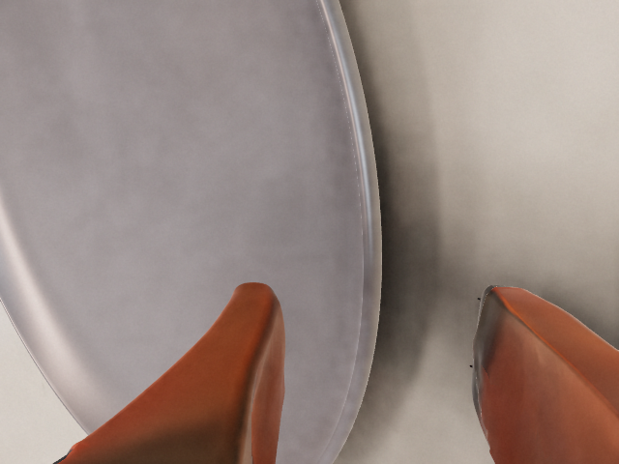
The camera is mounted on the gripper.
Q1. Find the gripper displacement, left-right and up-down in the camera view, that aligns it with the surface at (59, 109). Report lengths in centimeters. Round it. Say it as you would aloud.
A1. eleven centimetres left, then one centimetre up

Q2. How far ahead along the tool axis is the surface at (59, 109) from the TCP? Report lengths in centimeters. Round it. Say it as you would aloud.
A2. thirteen centimetres

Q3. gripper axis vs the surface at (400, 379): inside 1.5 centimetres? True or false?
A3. false

